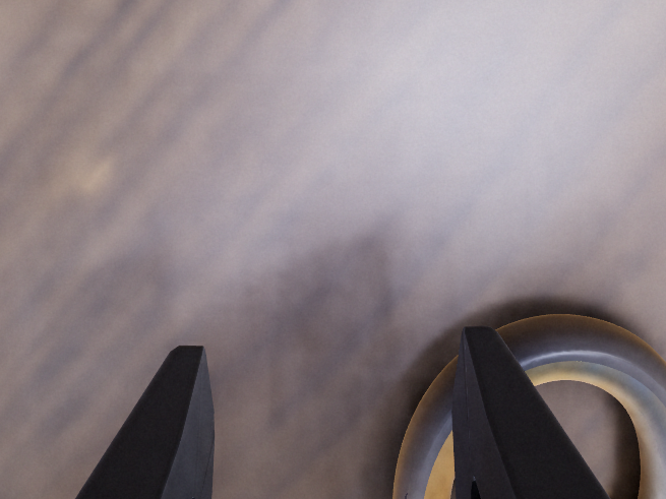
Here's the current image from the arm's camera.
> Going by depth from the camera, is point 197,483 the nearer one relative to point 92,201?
Yes.
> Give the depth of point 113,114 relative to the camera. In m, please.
0.125
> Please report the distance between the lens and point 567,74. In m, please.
0.124
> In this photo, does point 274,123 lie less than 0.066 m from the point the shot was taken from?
No.
